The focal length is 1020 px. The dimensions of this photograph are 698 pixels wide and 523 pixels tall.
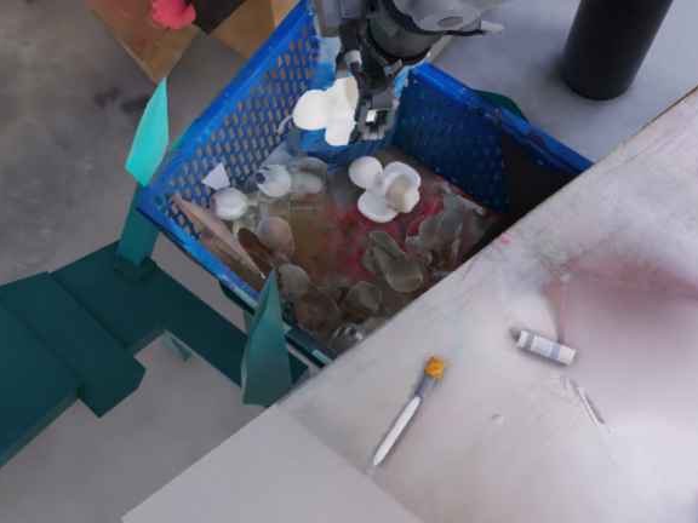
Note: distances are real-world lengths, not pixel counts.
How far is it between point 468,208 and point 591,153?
1.098ft

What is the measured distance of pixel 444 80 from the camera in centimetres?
134.4

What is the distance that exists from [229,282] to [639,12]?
0.731 m

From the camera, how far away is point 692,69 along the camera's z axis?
1.753 m

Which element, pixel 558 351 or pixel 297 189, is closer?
pixel 558 351

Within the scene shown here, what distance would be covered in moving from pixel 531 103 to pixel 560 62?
0.296 feet

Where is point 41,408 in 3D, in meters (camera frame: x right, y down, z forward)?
(-0.419, 0.201, 1.377)

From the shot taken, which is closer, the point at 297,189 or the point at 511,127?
the point at 511,127

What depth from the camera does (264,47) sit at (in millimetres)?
1363

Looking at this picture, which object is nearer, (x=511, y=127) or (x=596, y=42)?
(x=511, y=127)

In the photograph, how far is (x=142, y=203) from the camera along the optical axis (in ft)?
4.213

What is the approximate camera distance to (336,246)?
57.53 inches

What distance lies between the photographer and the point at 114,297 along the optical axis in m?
1.432

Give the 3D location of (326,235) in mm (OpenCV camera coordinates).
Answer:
(-32, -38, 1467)

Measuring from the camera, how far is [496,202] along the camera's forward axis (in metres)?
1.504

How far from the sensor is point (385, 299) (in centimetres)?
143.3
